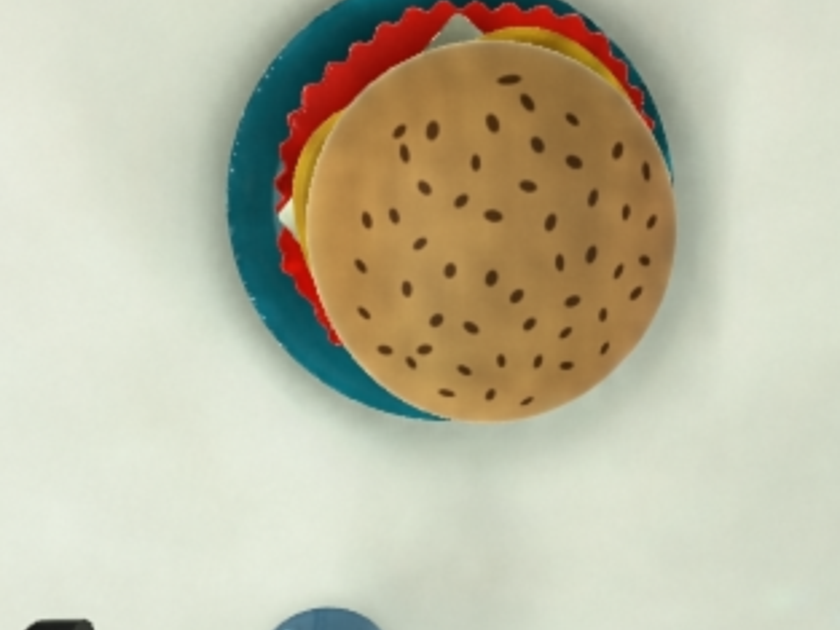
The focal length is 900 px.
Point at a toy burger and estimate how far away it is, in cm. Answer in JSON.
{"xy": [497, 277], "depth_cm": 14.4}
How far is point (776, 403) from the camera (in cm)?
24.0
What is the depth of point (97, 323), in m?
0.207
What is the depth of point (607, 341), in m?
0.156
